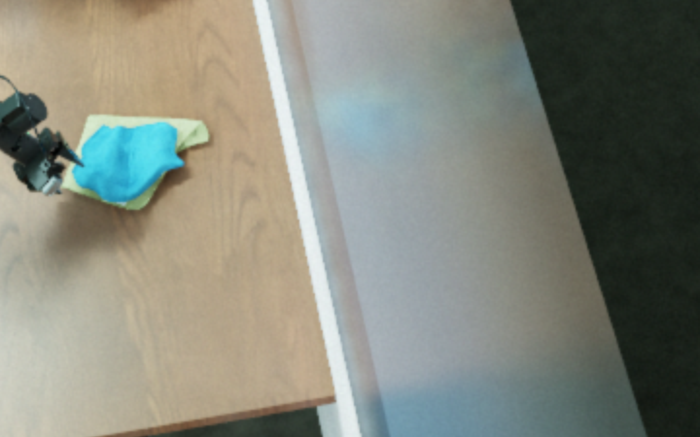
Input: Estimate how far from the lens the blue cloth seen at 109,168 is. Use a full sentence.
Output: The blue cloth seen at 109,168 has a depth from the camera of 3.50 m.
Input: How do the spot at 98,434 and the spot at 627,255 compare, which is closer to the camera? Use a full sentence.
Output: Of the spot at 98,434 and the spot at 627,255, the shallower in depth is the spot at 98,434.
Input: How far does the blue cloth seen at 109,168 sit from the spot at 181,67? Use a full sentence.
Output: The 3D distance between the spot at 181,67 and the blue cloth seen at 109,168 comes to 0.31 m.
